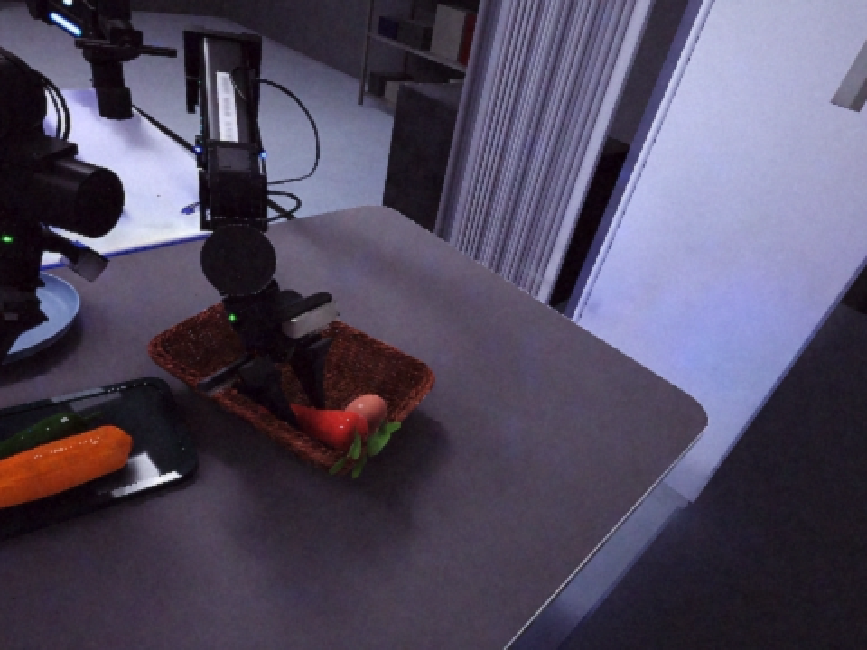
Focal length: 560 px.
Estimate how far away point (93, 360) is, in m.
0.68
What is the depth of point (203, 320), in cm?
68.4
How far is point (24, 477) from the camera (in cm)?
48.6
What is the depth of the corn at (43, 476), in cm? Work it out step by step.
Actual size ≈ 4.2 cm
Endpoints: (34, 449), (49, 494)
Size in the image = √((49 − 34)² + (494 − 449)²) = 47 px
Depth = focal length × actual size / size in the image = 560 × 4.2 / 47 = 50.0 cm
